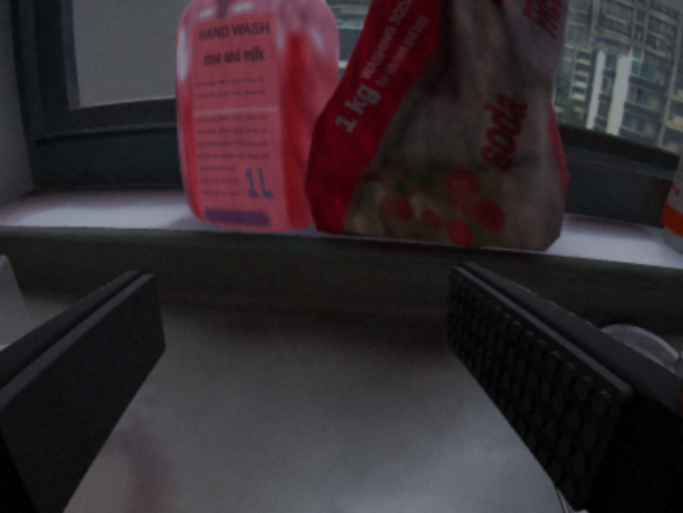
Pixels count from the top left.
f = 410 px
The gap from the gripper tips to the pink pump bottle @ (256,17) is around 7 inches.
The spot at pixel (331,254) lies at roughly 10 inches from the camera.
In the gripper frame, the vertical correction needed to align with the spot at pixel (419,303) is 2 inches down.
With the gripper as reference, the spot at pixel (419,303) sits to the right.
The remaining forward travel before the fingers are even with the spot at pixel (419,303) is 6 inches.
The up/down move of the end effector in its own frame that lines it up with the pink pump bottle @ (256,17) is 5 inches up.
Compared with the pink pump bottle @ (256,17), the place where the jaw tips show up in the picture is lower.
